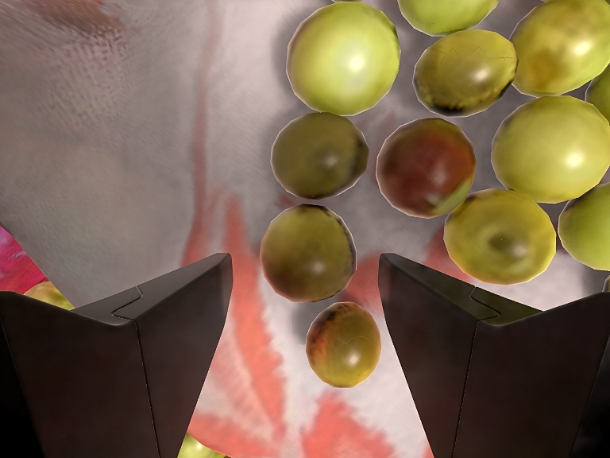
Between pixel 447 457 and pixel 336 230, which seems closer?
pixel 447 457

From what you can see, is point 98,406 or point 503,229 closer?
point 98,406

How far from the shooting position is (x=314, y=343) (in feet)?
0.398

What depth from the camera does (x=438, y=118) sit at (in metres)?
0.115

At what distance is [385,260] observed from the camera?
0.325 feet

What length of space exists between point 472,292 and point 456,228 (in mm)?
52

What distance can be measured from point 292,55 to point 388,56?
28 millimetres

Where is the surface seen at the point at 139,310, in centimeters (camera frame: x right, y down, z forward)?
(-2.8, 1.4, 6.1)

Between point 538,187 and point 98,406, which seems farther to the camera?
point 538,187

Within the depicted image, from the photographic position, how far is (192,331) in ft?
0.256

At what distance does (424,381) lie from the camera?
0.250 ft

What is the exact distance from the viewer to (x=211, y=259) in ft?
0.319

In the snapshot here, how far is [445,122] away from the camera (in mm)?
114

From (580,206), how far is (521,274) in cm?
3.6

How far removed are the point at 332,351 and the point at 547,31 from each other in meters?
0.117

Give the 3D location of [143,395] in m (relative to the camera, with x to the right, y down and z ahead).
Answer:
(-0.027, 0.028, 0.060)

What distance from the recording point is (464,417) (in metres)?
0.062
